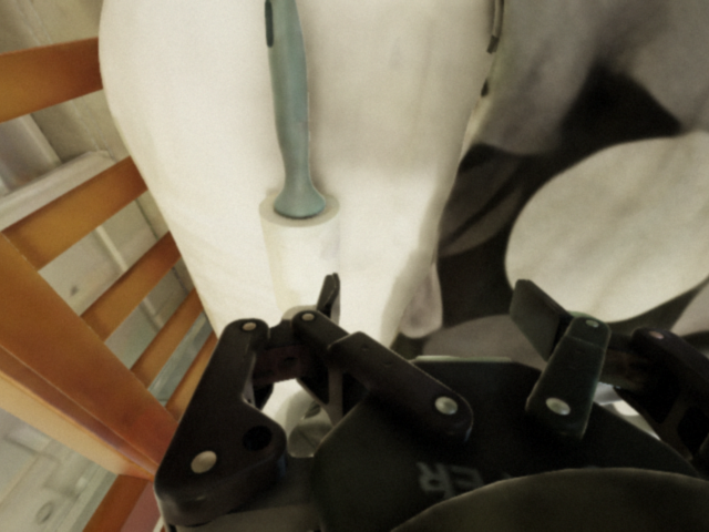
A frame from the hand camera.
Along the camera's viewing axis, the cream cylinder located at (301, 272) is 25 cm out.
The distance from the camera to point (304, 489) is 7 cm.
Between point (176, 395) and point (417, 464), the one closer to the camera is point (417, 464).
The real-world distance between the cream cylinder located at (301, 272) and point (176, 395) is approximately 35 cm.
